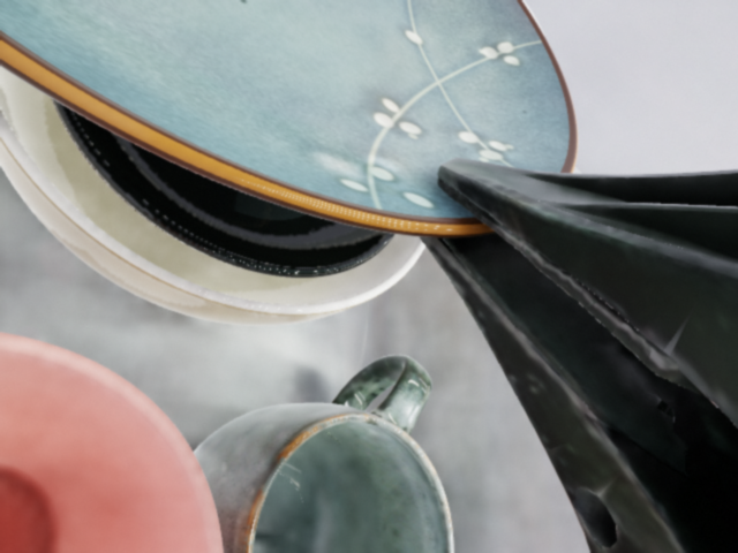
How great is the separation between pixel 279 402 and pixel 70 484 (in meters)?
0.11

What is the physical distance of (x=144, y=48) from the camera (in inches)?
3.69

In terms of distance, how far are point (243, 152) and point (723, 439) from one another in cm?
9.3

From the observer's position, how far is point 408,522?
7.55 inches

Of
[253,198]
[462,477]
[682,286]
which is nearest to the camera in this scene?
[682,286]

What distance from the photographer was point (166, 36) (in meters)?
0.10

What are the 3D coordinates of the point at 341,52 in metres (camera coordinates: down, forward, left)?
(-0.068, 0.142, 0.008)

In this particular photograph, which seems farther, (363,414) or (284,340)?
(284,340)

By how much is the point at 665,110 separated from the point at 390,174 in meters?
0.56

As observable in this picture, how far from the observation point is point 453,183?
106 millimetres

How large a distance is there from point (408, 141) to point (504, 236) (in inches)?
2.05

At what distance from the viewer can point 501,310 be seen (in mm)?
90

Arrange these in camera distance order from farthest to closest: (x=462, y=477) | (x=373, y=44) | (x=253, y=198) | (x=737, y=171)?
1. (x=462, y=477)
2. (x=253, y=198)
3. (x=373, y=44)
4. (x=737, y=171)

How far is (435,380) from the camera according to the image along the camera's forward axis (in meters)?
0.24

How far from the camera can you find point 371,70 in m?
0.15

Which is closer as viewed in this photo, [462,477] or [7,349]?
[7,349]

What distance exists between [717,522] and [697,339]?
25 mm

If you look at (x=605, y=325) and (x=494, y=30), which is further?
(x=494, y=30)

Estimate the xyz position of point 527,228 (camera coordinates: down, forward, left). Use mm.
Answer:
(-9, 85, -29)

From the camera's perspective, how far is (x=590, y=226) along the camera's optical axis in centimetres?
7.4

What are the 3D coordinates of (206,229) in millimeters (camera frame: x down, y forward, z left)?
(-16, 162, 56)

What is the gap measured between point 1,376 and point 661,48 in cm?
59.6

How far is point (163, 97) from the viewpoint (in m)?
0.08
